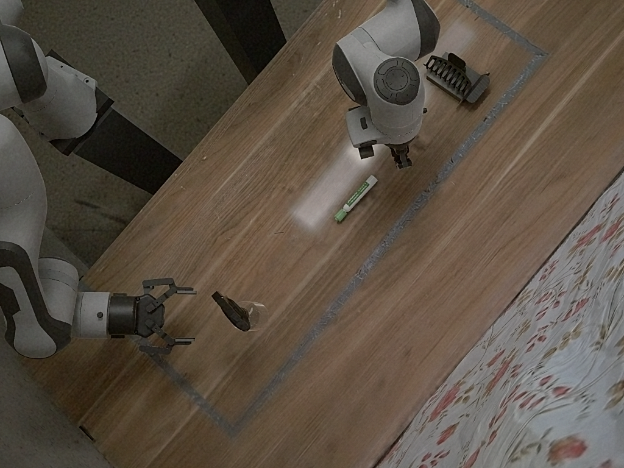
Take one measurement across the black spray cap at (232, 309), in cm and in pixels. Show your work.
Actual size ~ 9.4 cm
Edges: (215, 292), (250, 327)
Apparent size = sqrt((250 - 215)**2 + (327 - 292)**2) = 49 px
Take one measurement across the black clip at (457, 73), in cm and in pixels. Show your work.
Actual size ~ 10.4 cm
Edges: (432, 55), (471, 83)
Apparent size = sqrt((471 - 432)**2 + (83 - 55)**2) = 48 px
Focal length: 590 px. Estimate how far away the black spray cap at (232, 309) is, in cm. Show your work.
Distance from the camera = focal length * actual size / apparent size = 590 * 9.4 / 49 = 113.2 cm
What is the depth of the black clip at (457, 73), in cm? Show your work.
Distance from the camera = focal length * actual size / apparent size = 590 * 10.4 / 48 = 127.8 cm
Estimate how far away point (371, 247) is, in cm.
124.8
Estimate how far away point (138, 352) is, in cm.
128.9
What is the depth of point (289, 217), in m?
1.285
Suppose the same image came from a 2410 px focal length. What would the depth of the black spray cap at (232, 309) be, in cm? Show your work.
Distance from the camera = focal length * actual size / apparent size = 2410 * 9.4 / 49 = 462.3 cm
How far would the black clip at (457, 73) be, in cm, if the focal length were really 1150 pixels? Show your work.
Distance from the camera = focal length * actual size / apparent size = 1150 * 10.4 / 48 = 249.2 cm
